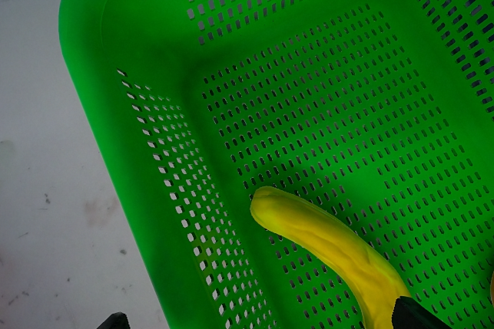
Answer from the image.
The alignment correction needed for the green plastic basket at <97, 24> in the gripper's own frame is 7.9 cm left and 9.7 cm up.
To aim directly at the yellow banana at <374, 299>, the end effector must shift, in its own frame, down.
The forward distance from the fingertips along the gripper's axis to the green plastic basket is 8.9 cm.
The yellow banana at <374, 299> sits 10.1 cm from the gripper's fingertips.
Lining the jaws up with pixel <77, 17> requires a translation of 8.4 cm left and 10.0 cm up.
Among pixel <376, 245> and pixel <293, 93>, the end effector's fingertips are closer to pixel <376, 245>.
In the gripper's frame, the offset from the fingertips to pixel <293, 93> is 3.5 cm right, 5.3 cm up and 15.6 cm forward.
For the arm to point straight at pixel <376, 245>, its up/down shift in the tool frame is 4.9 cm down.
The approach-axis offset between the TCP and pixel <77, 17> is 8.2 cm.
